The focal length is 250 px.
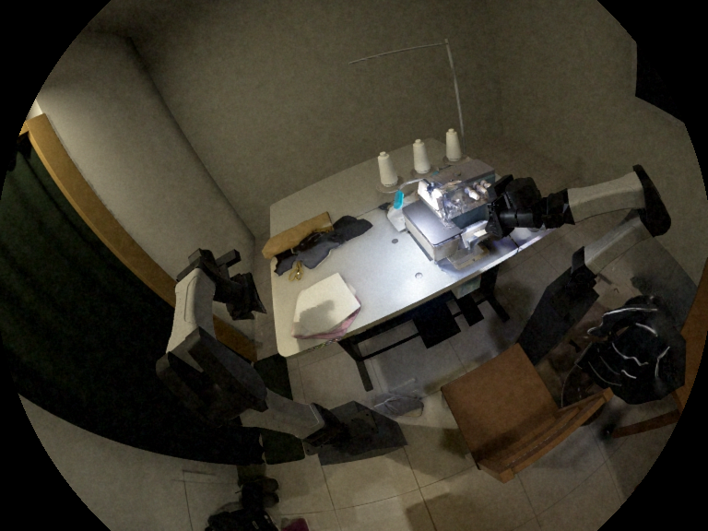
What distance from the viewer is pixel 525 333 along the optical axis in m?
0.768

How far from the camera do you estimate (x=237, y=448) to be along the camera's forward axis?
37.88 inches

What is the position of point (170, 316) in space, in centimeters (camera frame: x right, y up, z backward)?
(-94.4, -26.3, -101.1)

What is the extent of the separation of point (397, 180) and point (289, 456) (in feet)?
5.029

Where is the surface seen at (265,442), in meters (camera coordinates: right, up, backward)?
(-0.543, -1.084, -1.176)

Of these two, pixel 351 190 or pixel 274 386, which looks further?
pixel 274 386

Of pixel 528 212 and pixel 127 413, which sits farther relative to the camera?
pixel 127 413

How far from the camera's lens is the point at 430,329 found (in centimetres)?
132.0

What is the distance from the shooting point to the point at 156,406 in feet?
2.233

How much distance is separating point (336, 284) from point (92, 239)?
111.4 centimetres

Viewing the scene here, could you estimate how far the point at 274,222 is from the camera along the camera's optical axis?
4.118 ft

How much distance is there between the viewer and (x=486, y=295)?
135.6 cm

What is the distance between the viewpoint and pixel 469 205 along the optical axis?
69.4cm

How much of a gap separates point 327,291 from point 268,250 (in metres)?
0.427

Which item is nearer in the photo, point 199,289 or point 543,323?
point 199,289

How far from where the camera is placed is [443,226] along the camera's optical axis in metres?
0.708

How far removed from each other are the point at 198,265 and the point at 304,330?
0.424 meters
